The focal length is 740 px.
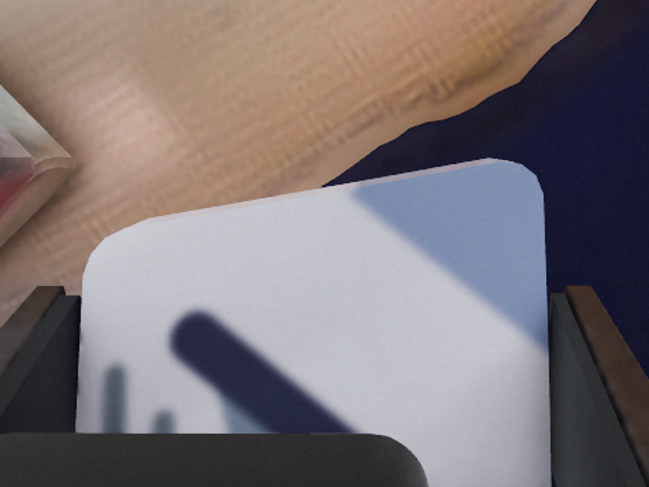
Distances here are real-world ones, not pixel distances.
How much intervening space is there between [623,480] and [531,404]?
0.032 meters

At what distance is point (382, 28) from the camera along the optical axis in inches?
7.80

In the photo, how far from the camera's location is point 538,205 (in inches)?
4.25

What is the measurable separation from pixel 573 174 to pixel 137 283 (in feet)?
0.419

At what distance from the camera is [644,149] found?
0.633ft

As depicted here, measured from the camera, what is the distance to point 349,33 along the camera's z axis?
19.9 cm

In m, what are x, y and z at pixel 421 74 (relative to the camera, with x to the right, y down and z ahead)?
(0.027, -0.047, 0.199)

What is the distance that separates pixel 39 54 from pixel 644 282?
0.581ft

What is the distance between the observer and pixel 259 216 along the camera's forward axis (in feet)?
0.364

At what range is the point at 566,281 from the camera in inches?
7.89

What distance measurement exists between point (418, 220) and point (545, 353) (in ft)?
0.090

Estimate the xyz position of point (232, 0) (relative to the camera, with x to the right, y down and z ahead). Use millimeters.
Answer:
(-25, -66, 200)

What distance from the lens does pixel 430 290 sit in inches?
4.35

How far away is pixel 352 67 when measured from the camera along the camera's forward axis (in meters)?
0.201

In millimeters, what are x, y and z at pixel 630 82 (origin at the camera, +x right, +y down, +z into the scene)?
(82, -43, 190)

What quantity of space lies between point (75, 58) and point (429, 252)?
0.452 feet

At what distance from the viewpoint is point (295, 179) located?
20.7cm
